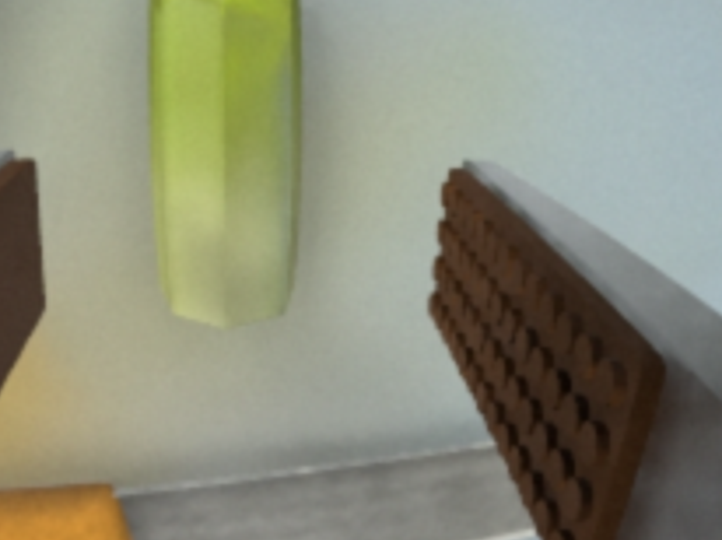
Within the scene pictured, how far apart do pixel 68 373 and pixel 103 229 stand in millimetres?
41

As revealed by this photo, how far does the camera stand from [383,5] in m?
0.152

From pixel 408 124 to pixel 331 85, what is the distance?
18 mm

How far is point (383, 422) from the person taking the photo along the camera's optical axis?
205 millimetres

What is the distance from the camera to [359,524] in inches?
8.33

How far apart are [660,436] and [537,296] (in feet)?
0.062

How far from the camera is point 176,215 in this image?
143mm

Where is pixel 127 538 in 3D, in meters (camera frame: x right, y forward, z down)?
(-0.061, 0.198, 0.071)

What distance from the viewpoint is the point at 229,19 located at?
0.124 metres

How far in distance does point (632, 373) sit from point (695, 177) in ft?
0.480

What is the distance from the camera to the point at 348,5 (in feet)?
0.497

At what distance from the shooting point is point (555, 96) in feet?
0.546

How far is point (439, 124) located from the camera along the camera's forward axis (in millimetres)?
166

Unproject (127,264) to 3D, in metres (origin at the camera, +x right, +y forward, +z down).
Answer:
(-0.051, 0.172, -0.002)

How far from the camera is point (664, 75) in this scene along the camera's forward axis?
0.167m

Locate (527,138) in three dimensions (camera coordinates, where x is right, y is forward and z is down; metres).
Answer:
(0.036, 0.170, -0.028)

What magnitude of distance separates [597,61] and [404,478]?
0.372 ft
